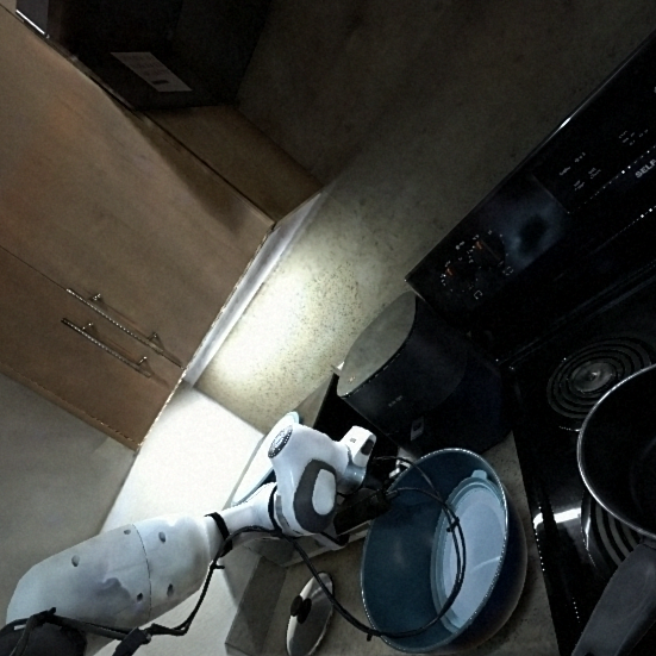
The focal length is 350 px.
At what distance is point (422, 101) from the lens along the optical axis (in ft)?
2.16

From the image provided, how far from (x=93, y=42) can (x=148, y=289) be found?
1.195 ft

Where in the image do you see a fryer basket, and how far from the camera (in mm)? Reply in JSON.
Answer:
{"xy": [480, 417], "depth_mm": 644}

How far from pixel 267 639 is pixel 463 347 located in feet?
3.05

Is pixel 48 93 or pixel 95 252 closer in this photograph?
pixel 48 93

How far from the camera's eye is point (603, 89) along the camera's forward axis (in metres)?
0.50

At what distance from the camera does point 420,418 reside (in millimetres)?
663

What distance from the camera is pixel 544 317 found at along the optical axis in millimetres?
668

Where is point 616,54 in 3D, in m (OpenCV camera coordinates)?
(0.445, -0.415, 0.561)

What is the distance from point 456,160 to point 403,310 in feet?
0.98

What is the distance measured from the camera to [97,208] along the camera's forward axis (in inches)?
23.67

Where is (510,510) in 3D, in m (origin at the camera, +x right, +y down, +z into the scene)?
(0.239, 0.241, 0.427)

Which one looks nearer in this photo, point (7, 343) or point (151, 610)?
point (151, 610)

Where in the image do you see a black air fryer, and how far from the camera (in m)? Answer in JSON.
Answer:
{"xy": [417, 374], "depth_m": 0.633}

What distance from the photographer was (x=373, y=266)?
842 millimetres

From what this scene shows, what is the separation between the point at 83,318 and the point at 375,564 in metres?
0.77

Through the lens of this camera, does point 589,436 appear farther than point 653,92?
No

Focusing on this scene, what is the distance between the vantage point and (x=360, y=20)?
62.6 cm

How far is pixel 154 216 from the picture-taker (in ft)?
1.90
